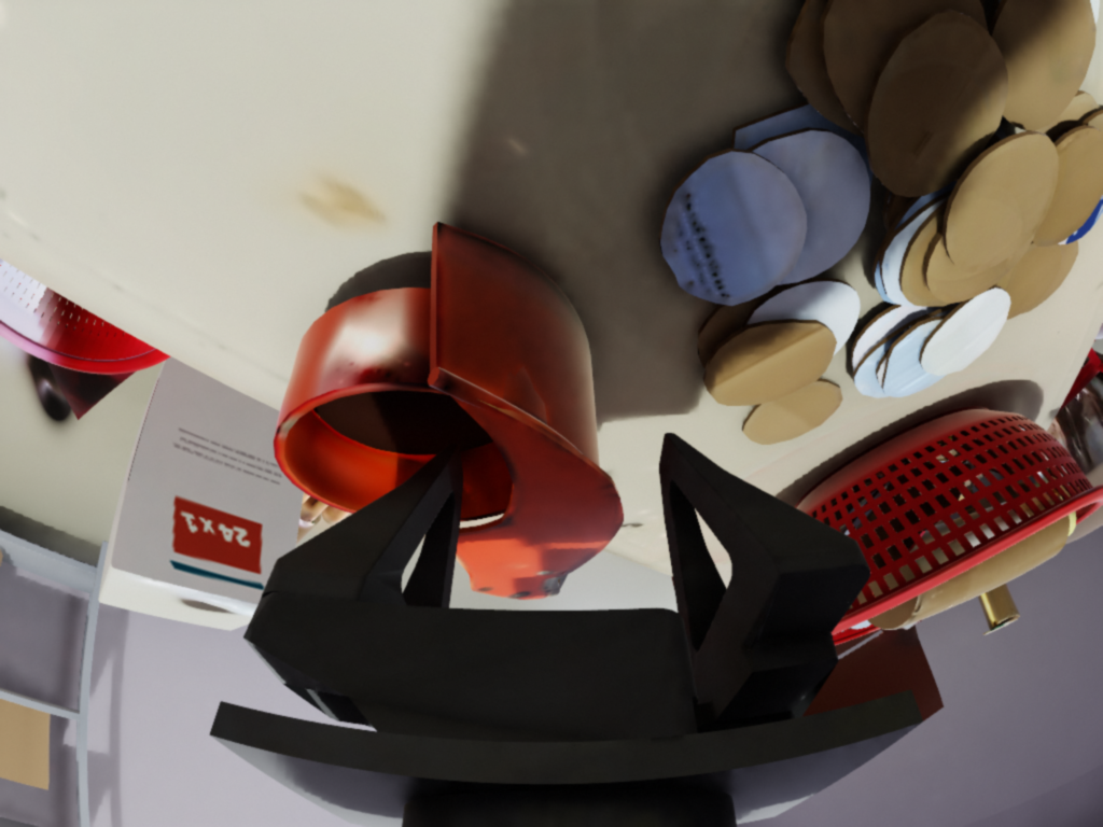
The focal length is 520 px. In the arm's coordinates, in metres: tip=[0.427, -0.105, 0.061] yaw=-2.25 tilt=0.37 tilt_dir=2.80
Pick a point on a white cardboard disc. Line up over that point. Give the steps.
White cardboard disc: pixel (739, 258)
Spot straight below the gripper: (545, 356)
Error right in the image ≈ 0.055 m
Error up in the image ≈ 0.046 m
Image right, in the arm's axes = (cos(yaw), sin(yaw)) = (cos(-2.25), sin(-2.25)) = (-0.628, -0.778)
Image up, in the arm's axes = (-sin(yaw), cos(yaw)) = (0.778, -0.628)
Move = error right * image right + error up * image up = 0.055 * (-0.628, -0.778) + 0.046 * (0.778, -0.628) = (0.001, -0.072) m
Target = tip + move = (0.427, -0.105) + (0.001, -0.072) = (0.428, -0.177) m
Distance to move = sqrt(0.001^2 + (-0.072)^2) = 0.072 m
Lined up before moving (within 0.02 m)? 0.072 >= 0.02, so no
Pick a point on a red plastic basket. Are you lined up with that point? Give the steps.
Red plastic basket: pixel (834, 486)
Spot straight below the gripper: (545, 356)
Error right in the image ≈ 0.174 m
Error up in the image ≈ -0.120 m
Image right, in the arm's axes = (cos(yaw), sin(yaw)) = (cos(-2.25), sin(-2.25)) = (-0.628, -0.778)
Image up, in the arm's axes = (-sin(yaw), cos(yaw)) = (0.778, -0.628)
Move = error right * image right + error up * image up = 0.174 * (-0.628, -0.778) + (-0.120) * (0.778, -0.628) = (-0.203, -0.060) m
Target = tip + move = (0.427, -0.105) + (-0.203, -0.060) = (0.224, -0.165) m
Distance to move = sqrt((-0.203)^2 + (-0.060)^2) = 0.212 m
Lined up (within 0.02 m)? 0.212 >= 0.02, so no
